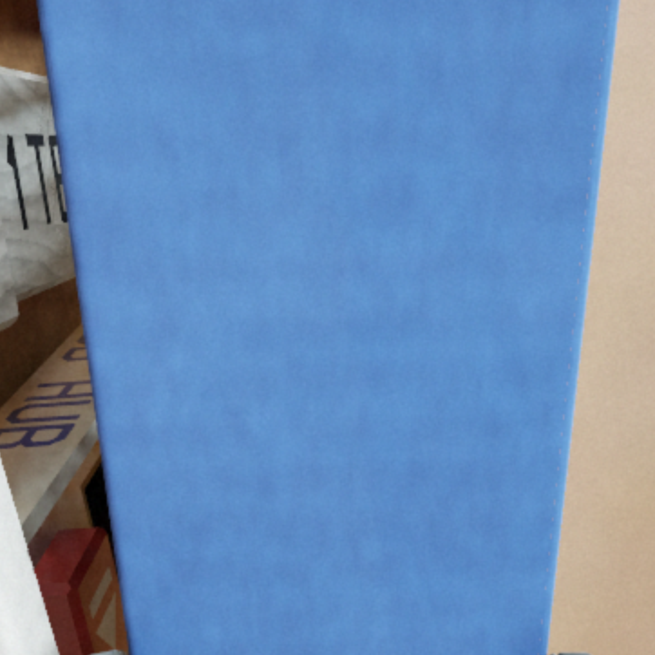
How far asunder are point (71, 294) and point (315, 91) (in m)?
0.210

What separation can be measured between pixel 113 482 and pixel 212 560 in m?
0.012

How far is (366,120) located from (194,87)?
1.3 cm

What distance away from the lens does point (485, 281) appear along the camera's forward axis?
71 mm

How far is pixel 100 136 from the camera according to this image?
0.067 m

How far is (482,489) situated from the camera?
0.079m

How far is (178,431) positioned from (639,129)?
2.016 ft

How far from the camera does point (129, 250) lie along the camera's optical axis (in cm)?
7.0

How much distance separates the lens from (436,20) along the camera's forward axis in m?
0.064

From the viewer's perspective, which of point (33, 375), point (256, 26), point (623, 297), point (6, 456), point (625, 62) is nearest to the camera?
point (256, 26)

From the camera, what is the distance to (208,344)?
0.073 metres

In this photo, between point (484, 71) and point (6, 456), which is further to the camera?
point (6, 456)

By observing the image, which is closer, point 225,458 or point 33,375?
point 225,458

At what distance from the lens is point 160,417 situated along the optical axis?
0.247 feet

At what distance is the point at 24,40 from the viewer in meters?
0.245

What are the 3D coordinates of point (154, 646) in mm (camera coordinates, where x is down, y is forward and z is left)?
(31, 85, 17)

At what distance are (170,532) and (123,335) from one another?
0.020 meters

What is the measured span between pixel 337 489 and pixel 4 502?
3.6cm

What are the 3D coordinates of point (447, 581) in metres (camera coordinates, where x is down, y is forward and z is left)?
(0.025, 0.082, -0.012)

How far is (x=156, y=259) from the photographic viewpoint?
70 mm

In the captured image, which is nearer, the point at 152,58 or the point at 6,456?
the point at 152,58

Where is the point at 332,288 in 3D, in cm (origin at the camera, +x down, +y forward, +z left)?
(-0.3, 7.1, 0.0)

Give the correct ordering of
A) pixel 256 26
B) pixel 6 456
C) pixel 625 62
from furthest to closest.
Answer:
pixel 625 62 → pixel 6 456 → pixel 256 26
